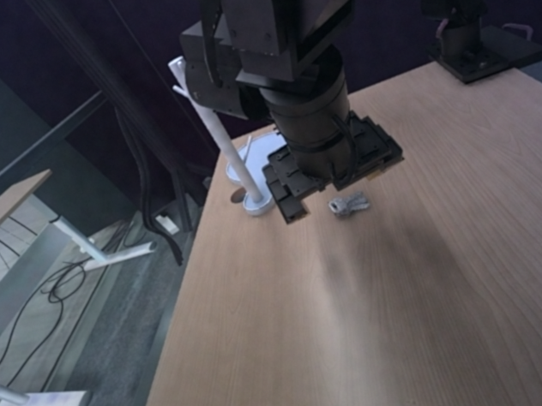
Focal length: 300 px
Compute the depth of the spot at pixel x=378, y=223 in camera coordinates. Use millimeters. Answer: 400
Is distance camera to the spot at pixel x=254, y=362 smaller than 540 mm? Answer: yep
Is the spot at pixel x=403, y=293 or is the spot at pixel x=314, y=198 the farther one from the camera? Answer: spot at pixel x=314, y=198
